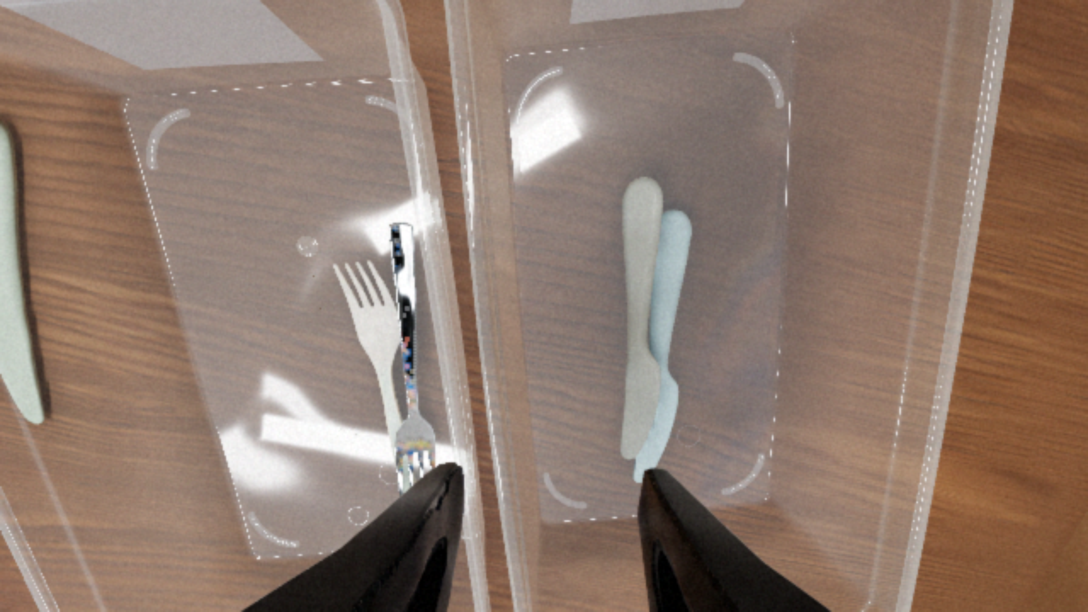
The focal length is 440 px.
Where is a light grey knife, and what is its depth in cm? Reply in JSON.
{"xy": [641, 403], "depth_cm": 26.6}
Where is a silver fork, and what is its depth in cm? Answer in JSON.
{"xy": [403, 259], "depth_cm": 24.4}
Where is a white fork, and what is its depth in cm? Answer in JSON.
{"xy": [383, 347], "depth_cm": 25.9}
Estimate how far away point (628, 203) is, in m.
0.24
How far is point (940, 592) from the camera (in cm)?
33.1
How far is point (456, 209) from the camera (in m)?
0.25
